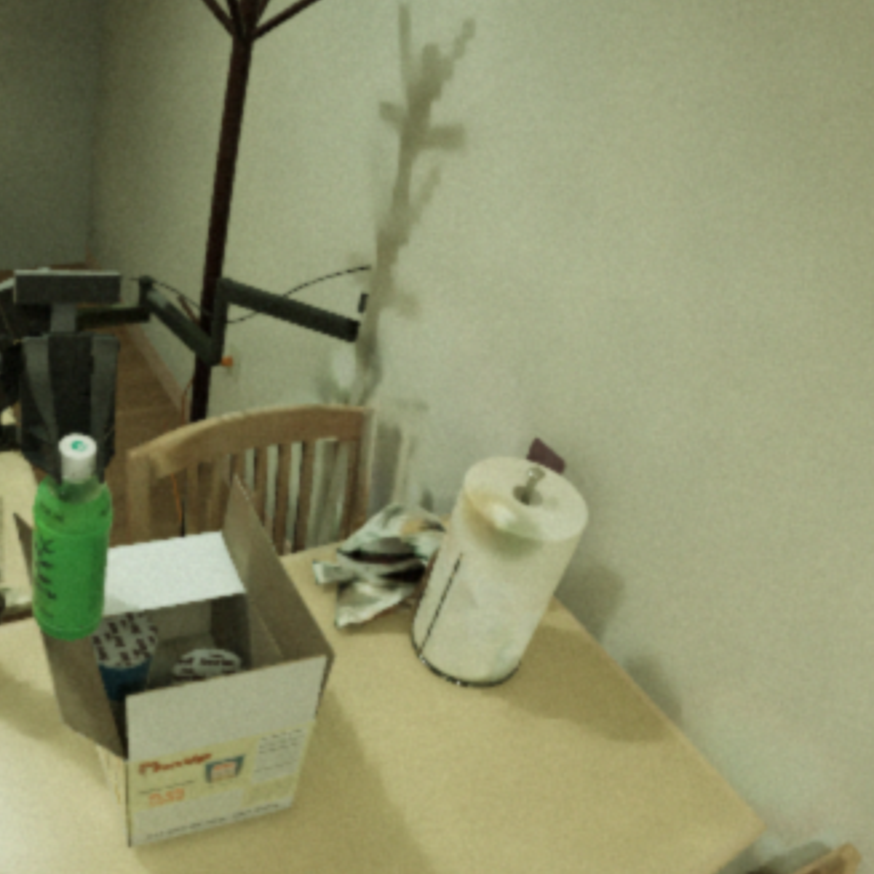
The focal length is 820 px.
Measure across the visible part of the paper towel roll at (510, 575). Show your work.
Actual size ≈ 15.8 cm
Edge pixels: (439, 550), (553, 591)
Size in pixels = sqrt((553 - 439)^2 + (591 - 550)^2) = 121 px
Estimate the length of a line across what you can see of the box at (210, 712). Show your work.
Actual size ≈ 35.4 cm
Edge pixels: (118, 548), (267, 812)
Size in pixels = sqrt((267 - 118)^2 + (812 - 548)^2) = 303 px
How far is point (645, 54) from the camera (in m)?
1.000
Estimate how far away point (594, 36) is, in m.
1.068
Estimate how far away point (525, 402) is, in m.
1.374
